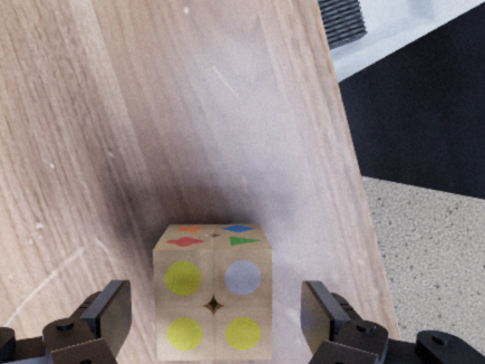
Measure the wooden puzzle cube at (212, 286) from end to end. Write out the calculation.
True span ≈ 6.5 cm
Endpoints: (212, 224), (212, 360)
Span in pixels = 360 - 224 = 136 px
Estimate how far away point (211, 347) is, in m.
0.154
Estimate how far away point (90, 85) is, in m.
0.186
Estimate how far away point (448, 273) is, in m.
1.080
